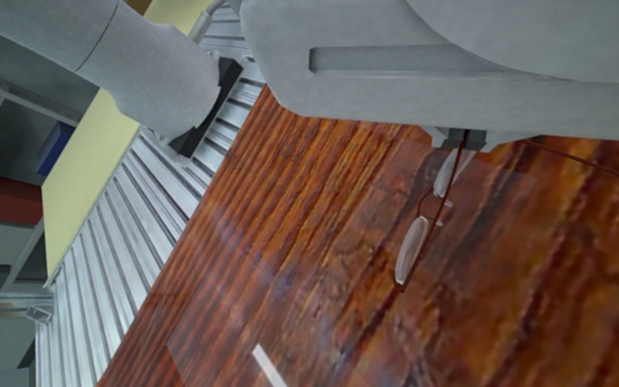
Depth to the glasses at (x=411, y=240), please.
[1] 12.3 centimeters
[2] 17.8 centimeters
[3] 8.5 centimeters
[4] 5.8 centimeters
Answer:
[2]
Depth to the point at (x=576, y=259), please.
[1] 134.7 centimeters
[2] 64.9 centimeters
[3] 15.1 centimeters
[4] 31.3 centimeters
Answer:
[3]
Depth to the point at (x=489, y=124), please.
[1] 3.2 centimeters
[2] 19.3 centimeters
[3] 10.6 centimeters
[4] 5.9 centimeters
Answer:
[3]
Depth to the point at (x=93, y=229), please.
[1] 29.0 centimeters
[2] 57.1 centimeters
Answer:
[2]
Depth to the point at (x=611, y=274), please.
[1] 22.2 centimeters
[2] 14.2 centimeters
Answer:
[2]
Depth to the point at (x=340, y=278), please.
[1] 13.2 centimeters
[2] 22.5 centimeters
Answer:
[2]
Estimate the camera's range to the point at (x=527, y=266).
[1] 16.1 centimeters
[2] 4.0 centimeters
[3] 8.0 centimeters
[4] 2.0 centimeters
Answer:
[1]
